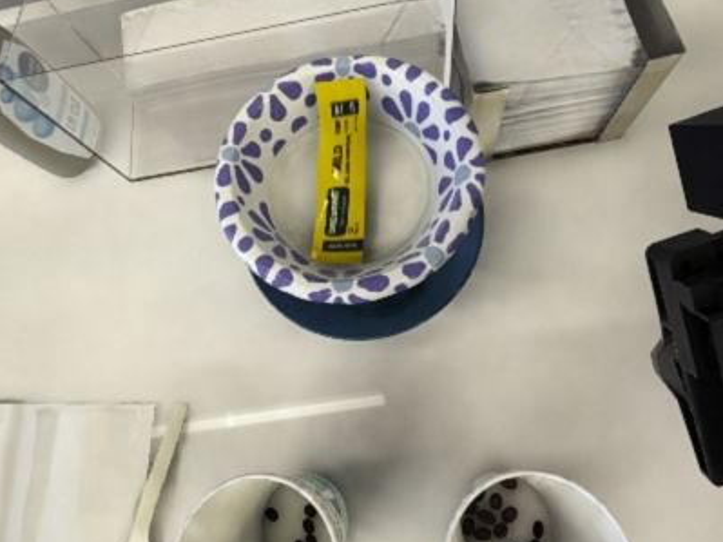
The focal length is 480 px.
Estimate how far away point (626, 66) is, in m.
0.336
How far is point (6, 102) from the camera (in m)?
0.375
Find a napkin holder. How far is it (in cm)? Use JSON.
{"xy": [475, 104], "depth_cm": 33.3}
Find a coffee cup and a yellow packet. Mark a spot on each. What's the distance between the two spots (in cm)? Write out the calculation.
Coffee cup: at (566, 517), depth ≈ 29.4 cm
Yellow packet: at (341, 109), depth ≈ 28.7 cm
Offset in the image plane ≈ 28.1 cm
Depth offset = 29.4 − 28.7 = 0.7 cm
Distance = √(offset in the image plane² + depth offset²) = √(28.1² + 0.7²) = 28.1 cm
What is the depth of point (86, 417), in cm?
39.0
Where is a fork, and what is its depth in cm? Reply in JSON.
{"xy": [151, 495], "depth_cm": 35.3}
